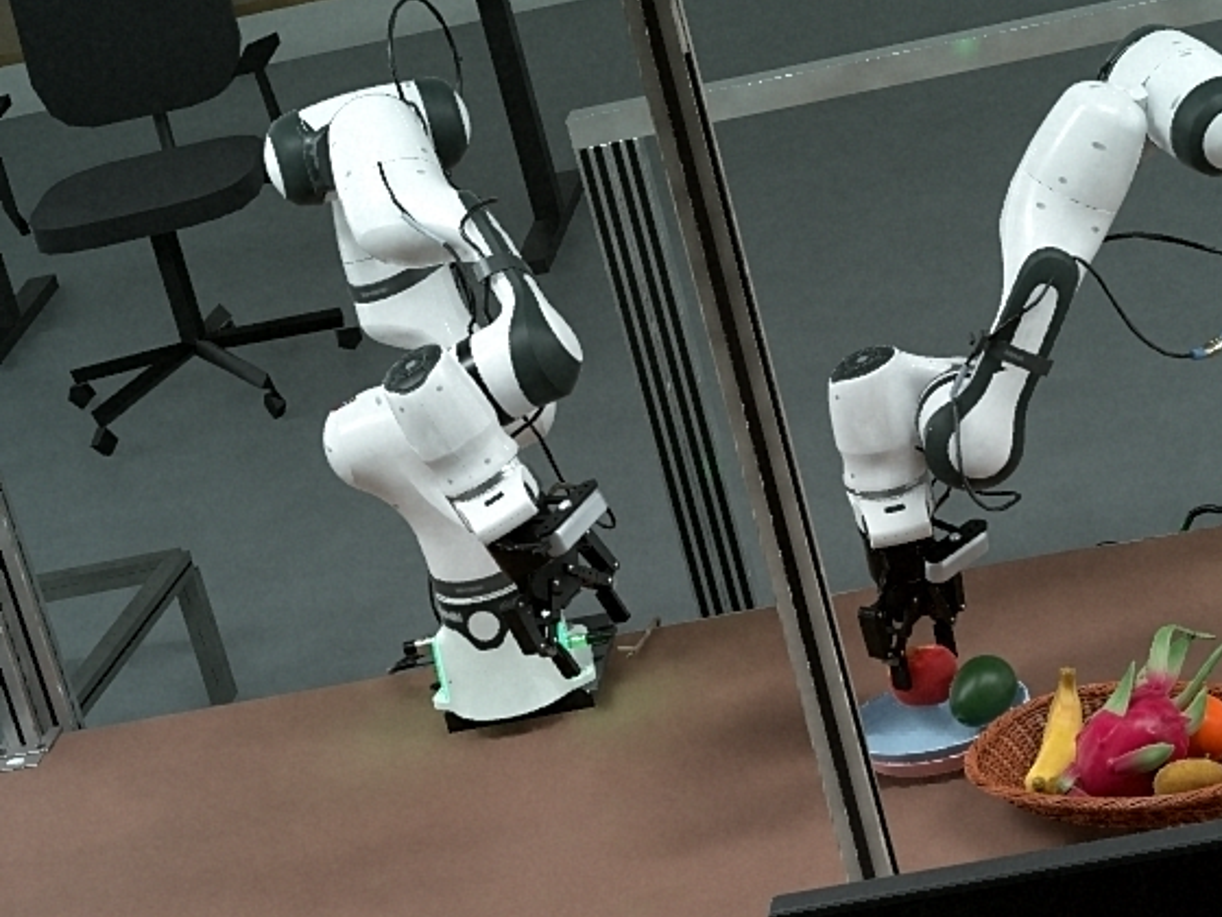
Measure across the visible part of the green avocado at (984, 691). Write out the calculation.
Real span ≈ 6.9 cm
Endpoints: (949, 691), (1016, 691)
Span in the image = 1016 - 949 = 67 px
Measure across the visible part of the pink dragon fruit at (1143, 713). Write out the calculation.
Real span ≈ 8.5 cm
Endpoints: (1111, 697), (1189, 736)
Span in the image = √((1189 - 1111)² + (736 - 697)²) = 87 px
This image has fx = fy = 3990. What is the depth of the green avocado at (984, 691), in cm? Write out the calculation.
Distance = focal length · real span / span in the image = 3990 · 6.9 / 67 = 410.9 cm
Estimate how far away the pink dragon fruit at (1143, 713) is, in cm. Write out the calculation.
Distance = focal length · real span / span in the image = 3990 · 8.5 / 87 = 389.8 cm
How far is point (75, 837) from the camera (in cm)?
447.1
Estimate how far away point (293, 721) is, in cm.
463.7
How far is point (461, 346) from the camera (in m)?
3.984
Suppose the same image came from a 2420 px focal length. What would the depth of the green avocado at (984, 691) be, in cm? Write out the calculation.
Distance = focal length · real span / span in the image = 2420 · 6.9 / 67 = 249.2 cm
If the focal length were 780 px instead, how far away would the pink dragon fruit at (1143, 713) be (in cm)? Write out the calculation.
Distance = focal length · real span / span in the image = 780 · 8.5 / 87 = 76.2 cm
